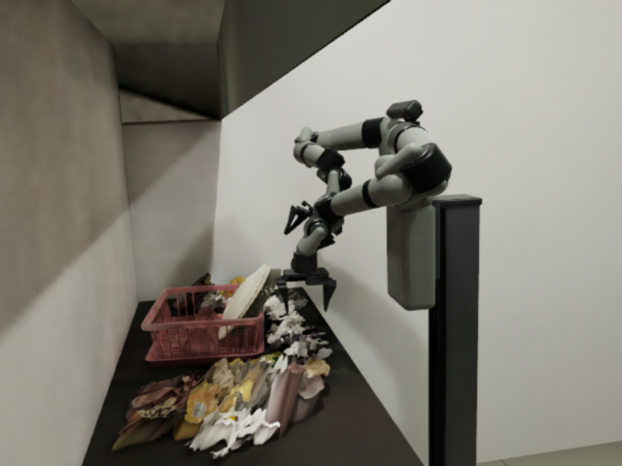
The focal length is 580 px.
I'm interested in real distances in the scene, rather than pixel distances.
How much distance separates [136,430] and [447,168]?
0.788 meters

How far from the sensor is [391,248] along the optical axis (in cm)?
161.9

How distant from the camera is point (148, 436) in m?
1.118

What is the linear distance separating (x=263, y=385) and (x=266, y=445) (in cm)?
15.4

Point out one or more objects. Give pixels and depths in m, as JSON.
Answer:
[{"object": "yellow snack wrapper", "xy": [192, 421], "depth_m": 1.130}, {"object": "pink crumpled wrapper", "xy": [277, 402], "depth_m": 1.166}, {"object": "pink plastic dish rack", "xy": [191, 323], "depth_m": 1.456}, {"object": "brown snack wrapper", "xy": [136, 426], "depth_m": 1.106}, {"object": "crumpled white scrap", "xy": [231, 413], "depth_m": 1.157}]

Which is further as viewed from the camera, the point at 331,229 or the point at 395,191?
the point at 331,229

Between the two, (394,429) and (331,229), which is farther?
(331,229)

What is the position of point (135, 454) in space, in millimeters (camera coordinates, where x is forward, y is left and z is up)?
(1078, 329, -417)

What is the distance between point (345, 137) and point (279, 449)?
0.950 metres

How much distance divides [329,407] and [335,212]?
428mm

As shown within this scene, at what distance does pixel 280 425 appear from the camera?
1127 mm

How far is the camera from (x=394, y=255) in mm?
1597

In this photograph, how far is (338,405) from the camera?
1243 millimetres

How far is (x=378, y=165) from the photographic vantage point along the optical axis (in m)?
1.584

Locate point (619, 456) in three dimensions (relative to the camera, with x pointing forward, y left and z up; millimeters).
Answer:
(2471, -1315, -954)

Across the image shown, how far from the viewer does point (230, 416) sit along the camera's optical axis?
115.2 cm

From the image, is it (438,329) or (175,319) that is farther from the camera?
(175,319)

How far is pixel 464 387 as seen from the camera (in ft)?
5.404
